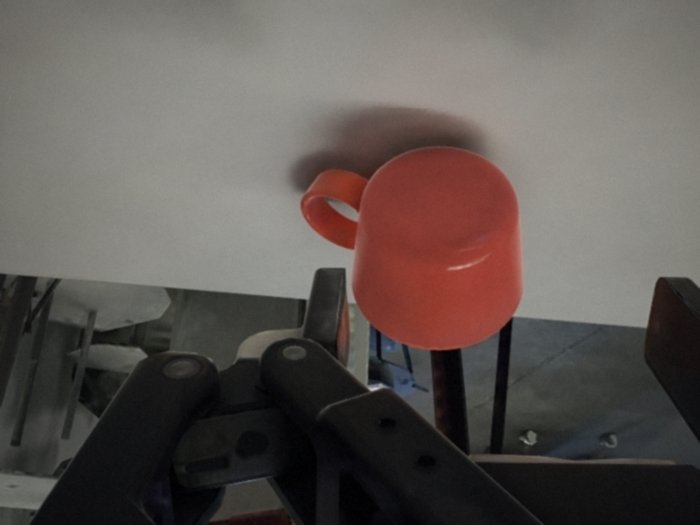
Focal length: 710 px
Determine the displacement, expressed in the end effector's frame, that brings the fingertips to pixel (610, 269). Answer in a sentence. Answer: The gripper should go 7.1 cm to the right, 4.3 cm down and 11.8 cm forward.
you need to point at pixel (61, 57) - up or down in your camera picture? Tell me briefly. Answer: Up.
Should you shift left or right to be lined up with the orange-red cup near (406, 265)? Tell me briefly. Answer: Left.
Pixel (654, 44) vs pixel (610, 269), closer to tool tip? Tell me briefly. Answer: The nearer one: pixel (654, 44).
